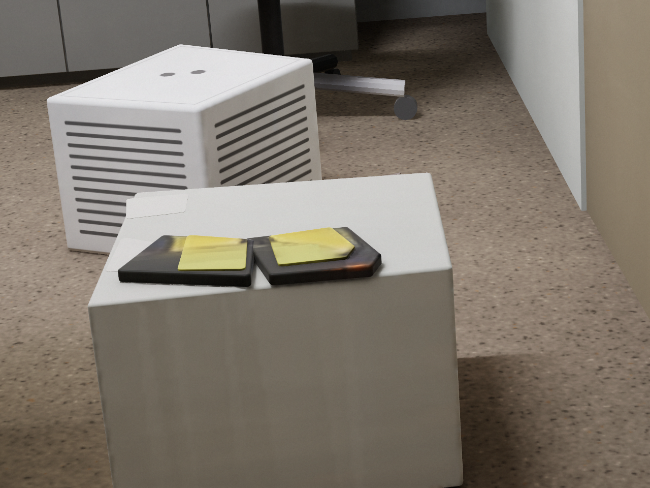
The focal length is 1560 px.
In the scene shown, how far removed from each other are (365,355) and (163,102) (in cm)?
100.4

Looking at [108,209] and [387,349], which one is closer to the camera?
[387,349]

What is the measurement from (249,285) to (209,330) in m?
0.078

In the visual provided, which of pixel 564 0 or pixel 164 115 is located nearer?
pixel 164 115

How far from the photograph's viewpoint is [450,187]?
3.249 metres

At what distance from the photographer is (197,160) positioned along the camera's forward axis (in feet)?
9.328

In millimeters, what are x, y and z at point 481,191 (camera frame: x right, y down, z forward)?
(323, -108, 3210)

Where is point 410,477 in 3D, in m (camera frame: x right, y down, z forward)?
(0.114, 0.311, 2.075)

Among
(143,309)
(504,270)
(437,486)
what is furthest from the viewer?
(504,270)

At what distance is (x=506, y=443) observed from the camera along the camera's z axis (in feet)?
7.197

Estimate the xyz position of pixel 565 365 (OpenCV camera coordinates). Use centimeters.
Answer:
(37.3, 18.9, 241.2)

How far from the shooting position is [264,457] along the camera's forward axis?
204.6 centimetres

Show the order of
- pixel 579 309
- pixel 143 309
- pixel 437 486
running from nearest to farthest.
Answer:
1. pixel 143 309
2. pixel 437 486
3. pixel 579 309

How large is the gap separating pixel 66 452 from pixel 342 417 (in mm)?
468

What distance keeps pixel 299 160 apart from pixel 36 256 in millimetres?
550

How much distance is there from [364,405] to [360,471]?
97 mm

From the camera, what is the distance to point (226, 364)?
6.544 feet

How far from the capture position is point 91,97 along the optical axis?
2928mm

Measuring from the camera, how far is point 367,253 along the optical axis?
78.60 inches

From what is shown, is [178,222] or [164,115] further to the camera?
[164,115]

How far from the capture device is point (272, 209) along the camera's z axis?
223.6 cm

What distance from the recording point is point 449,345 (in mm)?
2014

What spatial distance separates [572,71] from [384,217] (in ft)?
3.294
